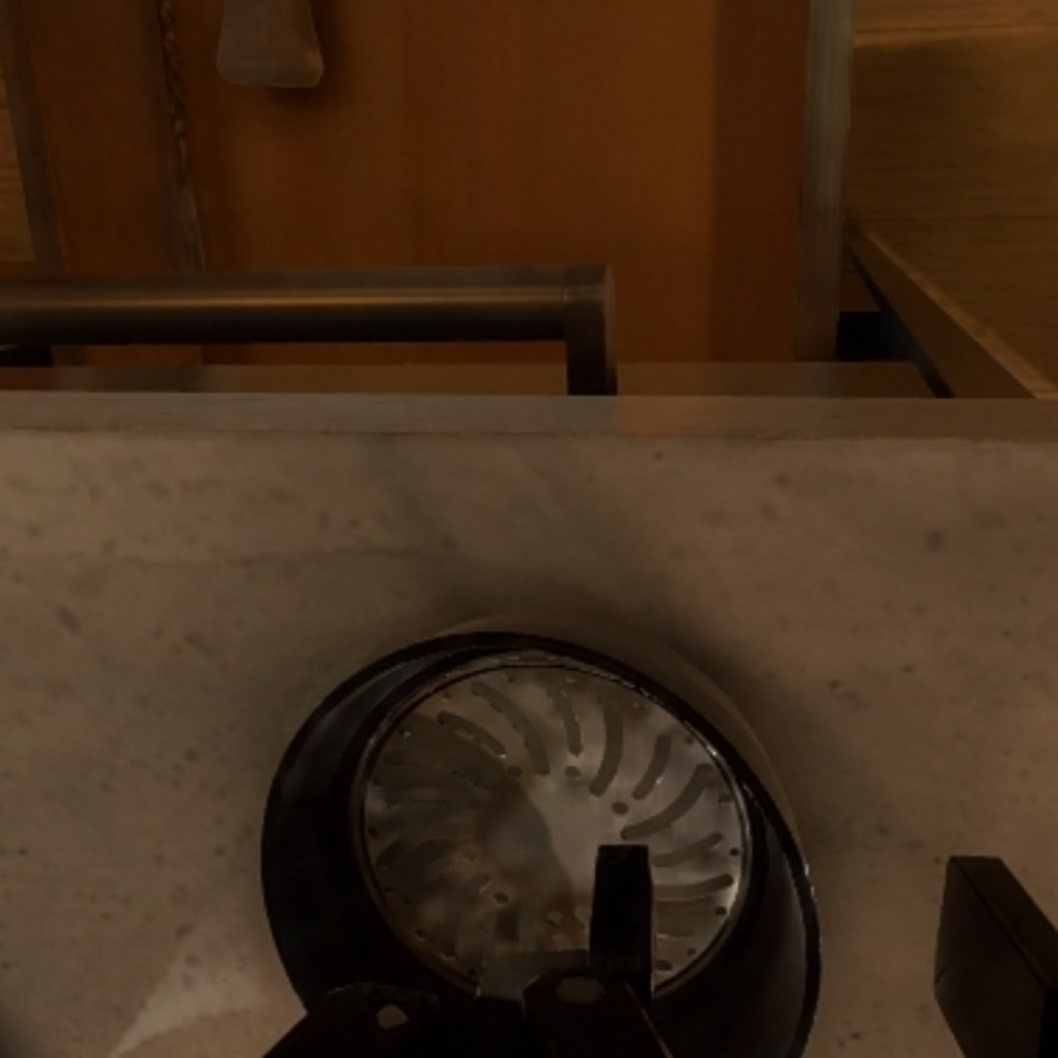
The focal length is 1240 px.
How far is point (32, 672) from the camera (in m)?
0.220
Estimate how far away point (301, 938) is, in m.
0.207
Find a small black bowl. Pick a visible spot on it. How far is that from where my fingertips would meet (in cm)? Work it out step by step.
Where the fingertips would meet: at (792, 915), depth ≈ 17.1 cm
Small black bowl: at (335, 899), depth ≈ 21.3 cm
Forward = object depth − fingertip depth = 21.3 − 17.1 = 4.2 cm
Right of the fingertips ≈ -7.1 cm
Down from the fingertips ≈ 0.5 cm
Total distance = √(forward² + right² + down²) = √(4.2² + (-7.1)² + 0.5²) = 8.3 cm
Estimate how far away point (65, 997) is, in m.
0.249
